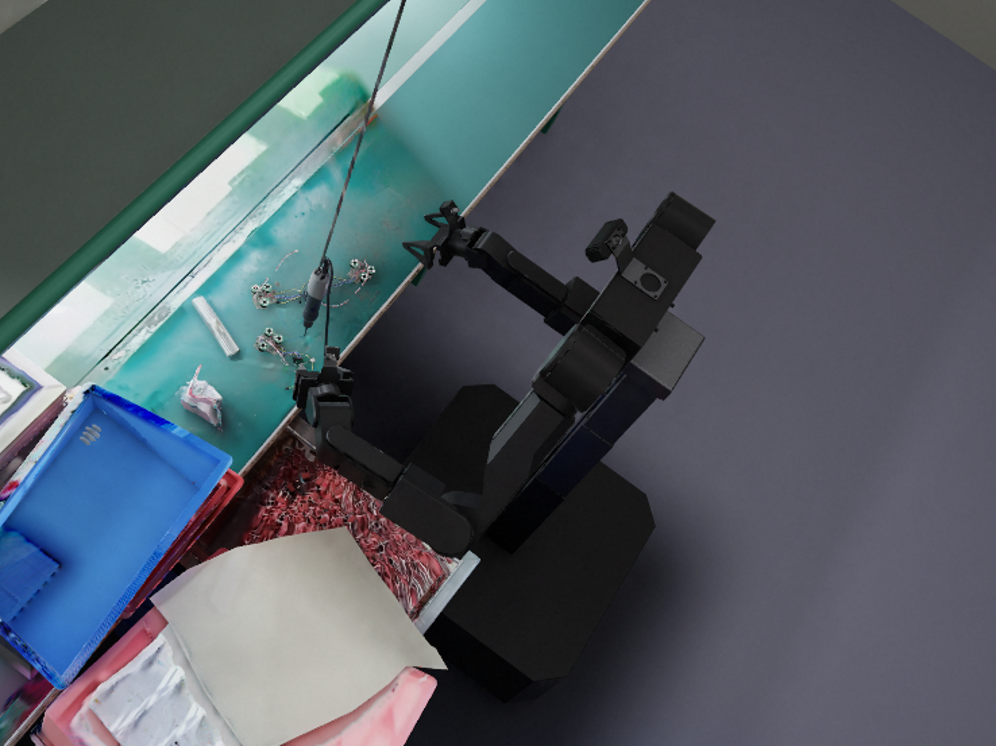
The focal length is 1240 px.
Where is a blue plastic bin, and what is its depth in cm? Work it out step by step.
Position in the image: (41, 584)
Edge pixels: (0, 633), (159, 416)
Size in pixels = √((159 − 0)² + (633 − 416)²) = 269 px
Physical size ≈ 43.5 cm
Distance = focal length × physical size ÷ size in pixels = 1240 × 43.5 ÷ 269 = 200.5 cm
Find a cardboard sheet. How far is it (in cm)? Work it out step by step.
Position in the image: (292, 671)
Edge pixels: (257, 543), (337, 718)
Size in pixels = √((337 − 257)² + (718 − 543)²) = 192 px
Physical size ≈ 33.4 cm
Distance = focal length × physical size ÷ size in pixels = 1240 × 33.4 ÷ 192 = 215.7 cm
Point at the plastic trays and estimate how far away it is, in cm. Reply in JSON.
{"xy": [69, 722], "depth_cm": 190.1}
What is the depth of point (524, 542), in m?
3.009
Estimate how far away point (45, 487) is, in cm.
212.5
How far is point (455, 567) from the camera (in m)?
2.446
